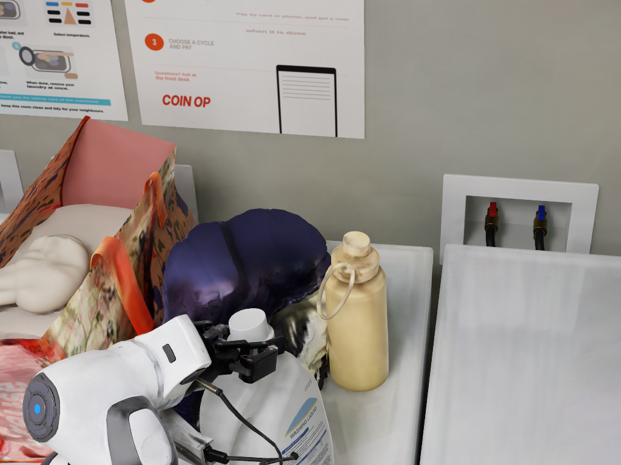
1. Verify: the yellow water bottle near 362,341 has smaller depth from the camera than point 147,419. Write 1 for yes and 0 for no.
0
2. How far back from the lens is point 216,141? Round it.
222 cm
3. I'd like the distance from the camera to point 180,194. Round it.
230 cm
4. Along the viewing direction, how far away is point 138,123? Round it.
222 cm
5. Can you tell how far point 205,267 is from the camera? Round it.
178 cm
6. How far from the camera would you say point 128,318 is? Round it.
172 cm
7. If I'm looking through this camera, how far away is point 63,181? Round it.
201 cm
